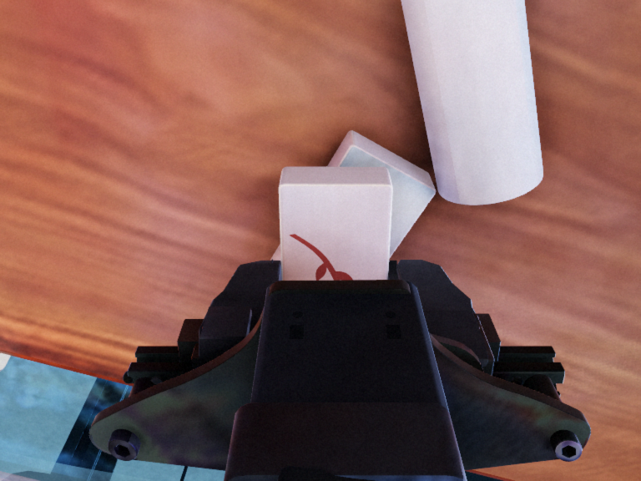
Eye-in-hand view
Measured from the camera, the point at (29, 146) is 193 millimeters away.
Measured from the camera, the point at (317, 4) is 174 millimeters away.
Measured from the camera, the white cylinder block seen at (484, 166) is 165 millimeters away.
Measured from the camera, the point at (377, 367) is 95 millimeters away.
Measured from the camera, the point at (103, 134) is 191 millimeters away.
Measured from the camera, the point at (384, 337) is 102 millimeters away.
